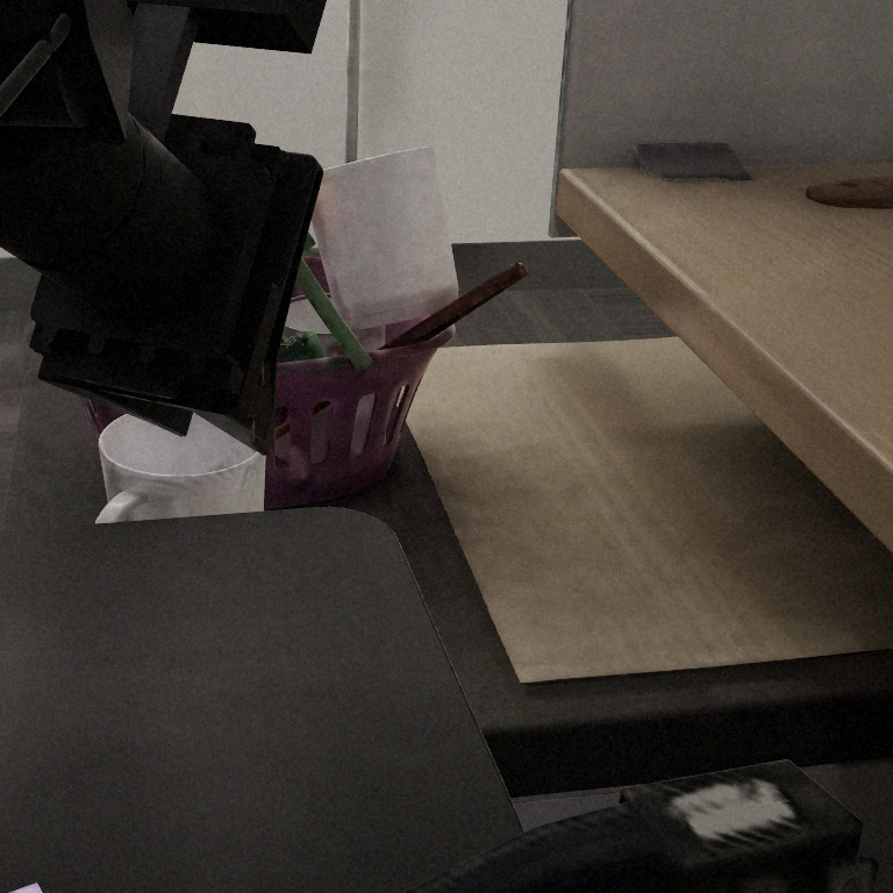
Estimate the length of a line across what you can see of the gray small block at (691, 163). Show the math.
True size ~ 6.2 cm
Opposite edges: (639, 163), (741, 163)
Apparent size = 741 - 639 = 102 px
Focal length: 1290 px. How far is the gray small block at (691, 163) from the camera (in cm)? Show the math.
Distance = focal length * true size / apparent size = 1290 * 6.2 / 102 = 78.4 cm
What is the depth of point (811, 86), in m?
0.778
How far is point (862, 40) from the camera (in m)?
0.772
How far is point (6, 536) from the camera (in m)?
0.342
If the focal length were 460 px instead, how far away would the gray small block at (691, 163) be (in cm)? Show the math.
Distance = focal length * true size / apparent size = 460 * 6.2 / 102 = 28.0 cm
